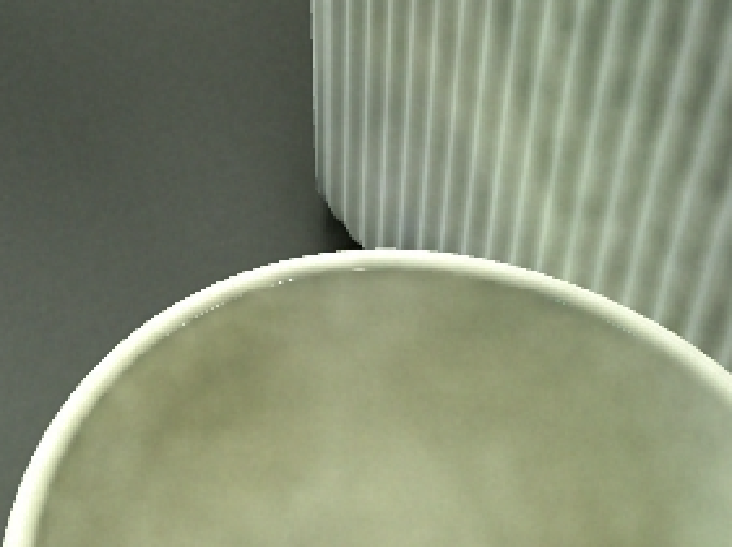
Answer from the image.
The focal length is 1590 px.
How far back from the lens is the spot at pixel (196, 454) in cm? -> 17.9 centimeters
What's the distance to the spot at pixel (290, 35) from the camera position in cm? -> 36.2 centimeters
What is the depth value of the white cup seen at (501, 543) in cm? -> 20.0 centimeters
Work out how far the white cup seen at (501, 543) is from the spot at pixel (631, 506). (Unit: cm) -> 2.4 centimeters
